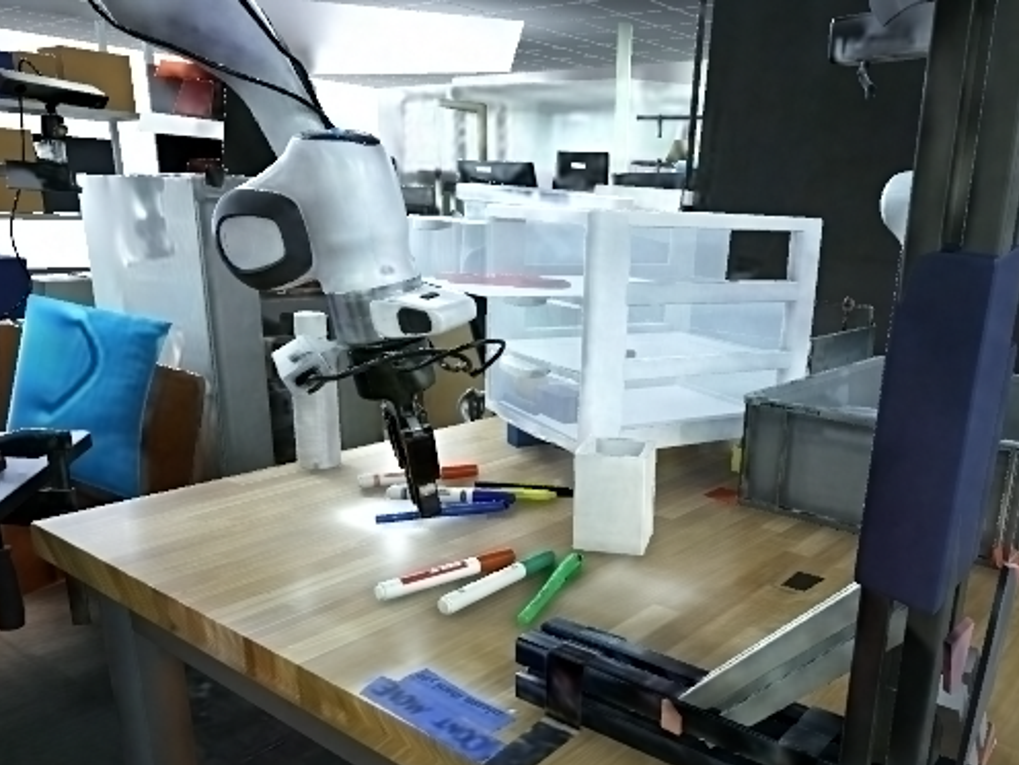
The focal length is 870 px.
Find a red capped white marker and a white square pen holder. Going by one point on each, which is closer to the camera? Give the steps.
Red capped white marker: pixel (383, 589), depth ≈ 69.7 cm
White square pen holder: pixel (625, 513), depth ≈ 80.4 cm
Comparison: 69.7 < 80.4
Closer: red capped white marker
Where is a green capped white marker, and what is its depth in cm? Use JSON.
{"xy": [518, 570], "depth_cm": 74.5}
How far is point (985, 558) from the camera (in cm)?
82.0
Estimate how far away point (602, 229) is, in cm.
86.8
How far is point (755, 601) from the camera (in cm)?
73.2
